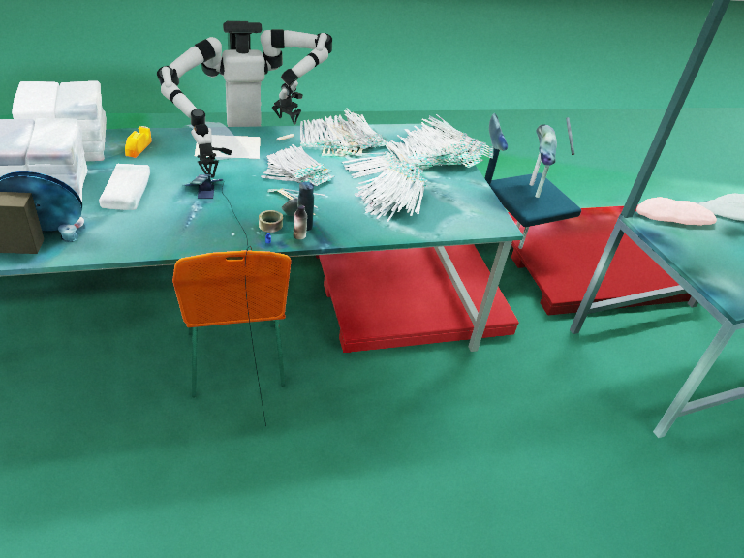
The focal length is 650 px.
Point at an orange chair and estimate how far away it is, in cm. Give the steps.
Location: (196, 278)
Endpoints: (187, 327), (284, 315)
Size in pixels = √((284 − 187)² + (327 − 315)²) = 98 px
Actual size ≈ 40.5 cm
Distance = focal length × actual size ÷ size in pixels = 650 × 40.5 ÷ 98 = 268.6 cm
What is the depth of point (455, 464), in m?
2.843
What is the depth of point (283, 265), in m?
2.498
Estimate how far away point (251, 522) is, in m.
2.535
